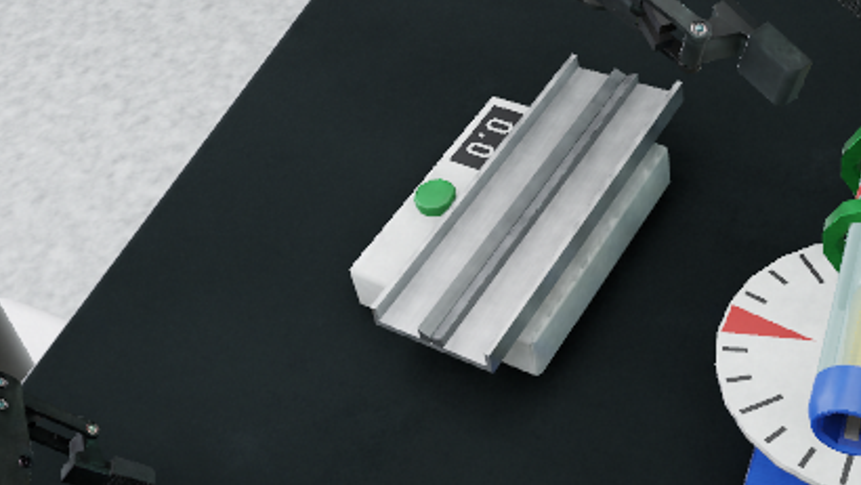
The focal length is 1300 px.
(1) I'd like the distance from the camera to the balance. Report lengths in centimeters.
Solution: Depth: 55.5 centimeters.
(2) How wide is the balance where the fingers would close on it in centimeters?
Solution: My estimate is 10.1 centimeters.
